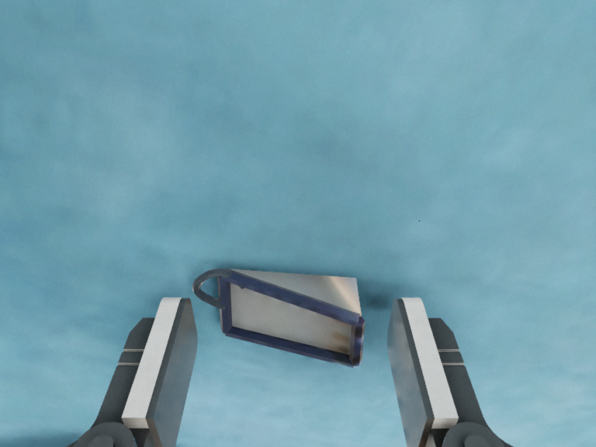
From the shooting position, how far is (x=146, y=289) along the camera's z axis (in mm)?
139

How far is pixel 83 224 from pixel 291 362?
8.1 cm

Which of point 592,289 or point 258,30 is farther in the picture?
point 592,289

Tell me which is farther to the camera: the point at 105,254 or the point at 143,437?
the point at 105,254

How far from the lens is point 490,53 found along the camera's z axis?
9.7cm

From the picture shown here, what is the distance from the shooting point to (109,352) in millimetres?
156

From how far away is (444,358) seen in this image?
0.114 meters

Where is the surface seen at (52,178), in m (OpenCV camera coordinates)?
(-0.061, -0.011, 0.115)

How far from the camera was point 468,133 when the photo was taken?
0.108 metres

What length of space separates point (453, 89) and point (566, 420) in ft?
0.491

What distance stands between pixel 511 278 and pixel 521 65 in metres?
0.064

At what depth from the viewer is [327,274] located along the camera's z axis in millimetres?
135

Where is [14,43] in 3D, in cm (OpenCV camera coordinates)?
(-5.8, -3.7, 9.6)

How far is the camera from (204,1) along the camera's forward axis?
0.091 meters

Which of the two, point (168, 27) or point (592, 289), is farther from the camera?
point (592, 289)

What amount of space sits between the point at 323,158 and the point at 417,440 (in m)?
0.068

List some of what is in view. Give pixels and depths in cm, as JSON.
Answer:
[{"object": "small dark-framed wedge", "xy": [268, 320], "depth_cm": 13.8}]

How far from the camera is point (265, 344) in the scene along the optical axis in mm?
141
